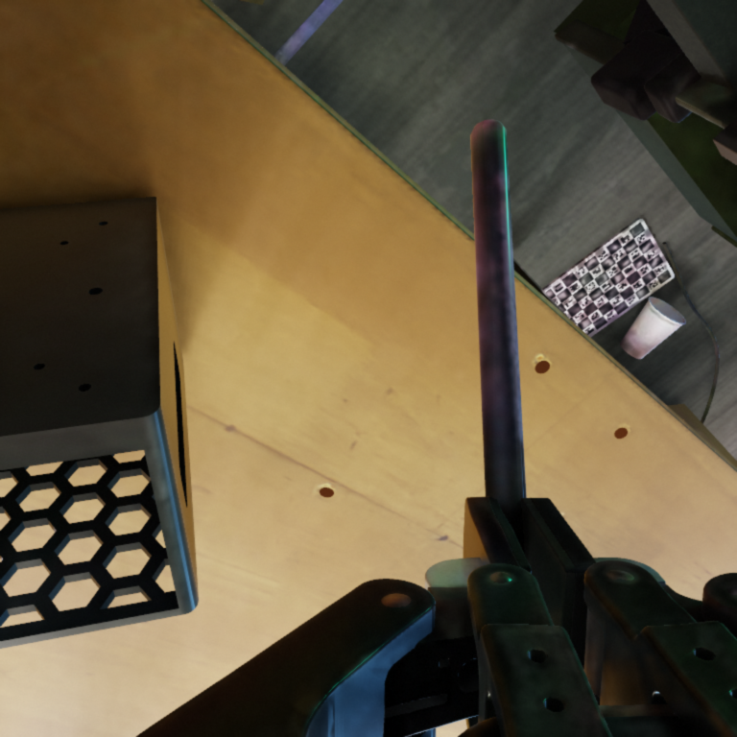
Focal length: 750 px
Q1. What's the z-distance of the black basket at pixel (110, 281) from the camera, in cm?
A1. Its depth is about 23.4cm.

Q2. What's the z-distance of the surface at (138, 43) from the camera, in cm?
A2. Its depth is about 25.6cm.

Q3. What's the z-distance of the pen at pixel (507, 408) from the camera, in cm?
A3. Its depth is about 17.2cm.

Q4. What's the z-distance of the surface at (414, 16) from the camera, in cm?
A4. Its depth is about 110.3cm.

Q5. What's the z-distance of the surface at (246, 317) from the camera, in cm?
A5. Its depth is about 32.8cm.

Q6. What's the z-distance of the surface at (185, 485) from the camera, in cm?
A6. Its depth is about 24.2cm.

Q7. If I'm looking through this camera, how far away is the surface at (272, 733), in cm?
A7. Around 8.9cm.

